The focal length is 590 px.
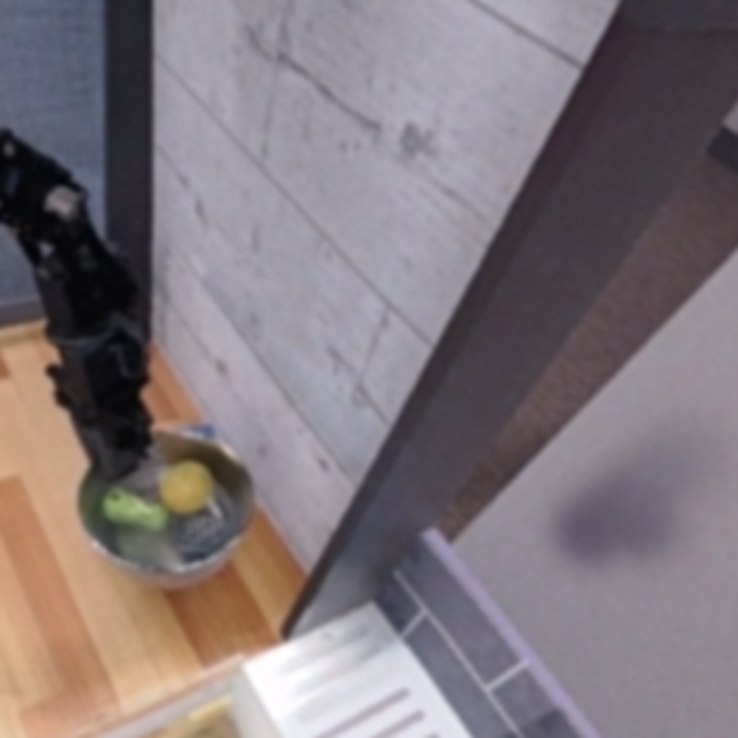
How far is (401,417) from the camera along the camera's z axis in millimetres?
268

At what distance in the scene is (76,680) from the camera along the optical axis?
31.4 cm

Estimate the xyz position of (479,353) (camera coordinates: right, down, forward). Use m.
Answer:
(0.039, 0.002, 0.253)

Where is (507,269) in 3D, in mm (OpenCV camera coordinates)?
(41, -24, 225)

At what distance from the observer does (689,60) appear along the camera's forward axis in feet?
0.695

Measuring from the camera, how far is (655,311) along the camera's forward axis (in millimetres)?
2106

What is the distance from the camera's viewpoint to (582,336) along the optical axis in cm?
189.1

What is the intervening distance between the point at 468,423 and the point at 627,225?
93 mm

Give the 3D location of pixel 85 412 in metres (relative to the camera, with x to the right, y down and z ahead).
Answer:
(-0.181, 0.031, 0.357)

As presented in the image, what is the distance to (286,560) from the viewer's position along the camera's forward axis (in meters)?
0.437

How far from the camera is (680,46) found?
0.673 feet

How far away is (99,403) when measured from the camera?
34.8 cm

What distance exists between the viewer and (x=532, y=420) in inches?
60.97
